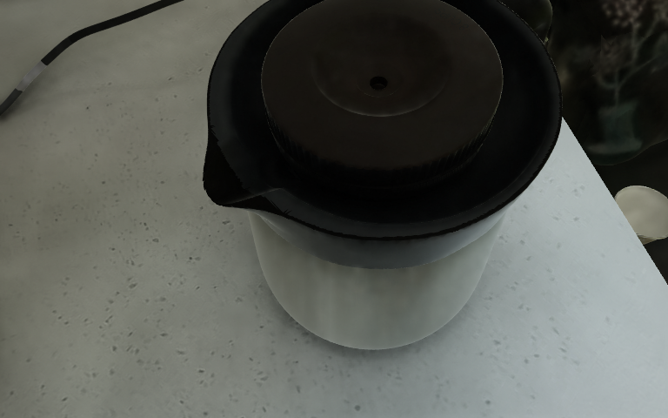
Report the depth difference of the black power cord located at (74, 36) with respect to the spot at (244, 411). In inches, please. ~5 in
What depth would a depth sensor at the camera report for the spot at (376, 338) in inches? ~9 in
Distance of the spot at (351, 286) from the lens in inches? ~7 in
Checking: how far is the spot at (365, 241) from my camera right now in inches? ~5 in
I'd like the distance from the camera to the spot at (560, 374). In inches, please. ~10 in
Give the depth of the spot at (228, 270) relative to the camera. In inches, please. ~12 in
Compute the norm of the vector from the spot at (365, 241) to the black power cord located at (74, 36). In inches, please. ~16 in
